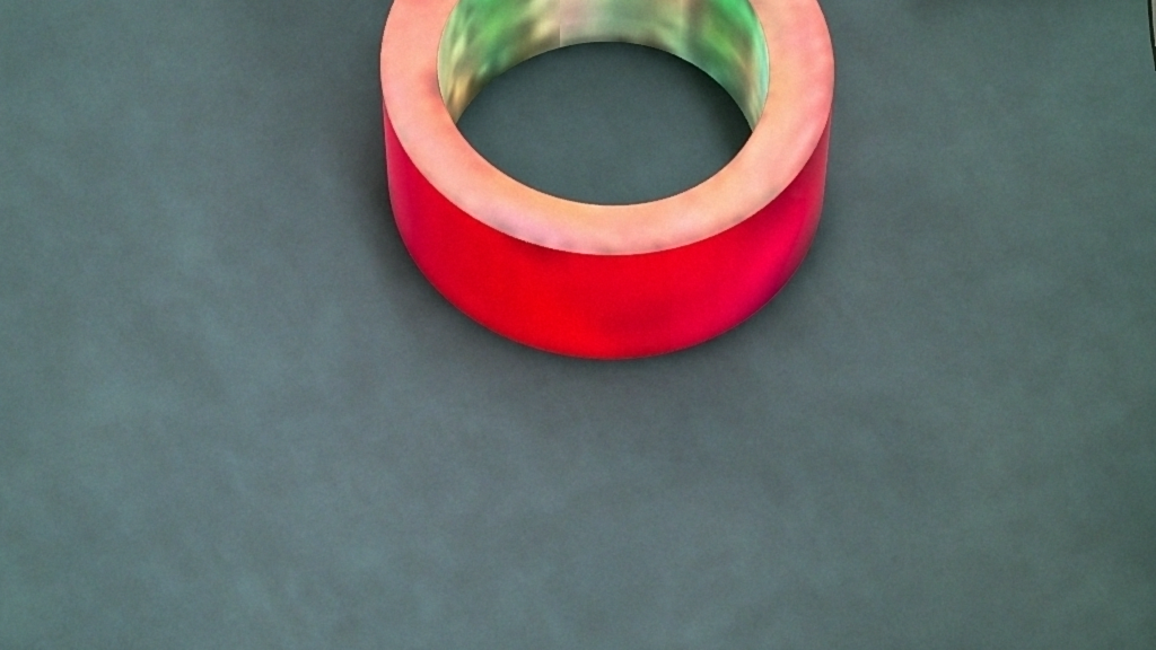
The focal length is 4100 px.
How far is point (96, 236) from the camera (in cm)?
94.4
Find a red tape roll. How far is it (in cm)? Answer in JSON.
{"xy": [569, 277], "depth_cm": 90.1}
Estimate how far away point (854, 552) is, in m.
0.906
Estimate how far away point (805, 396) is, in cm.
92.6
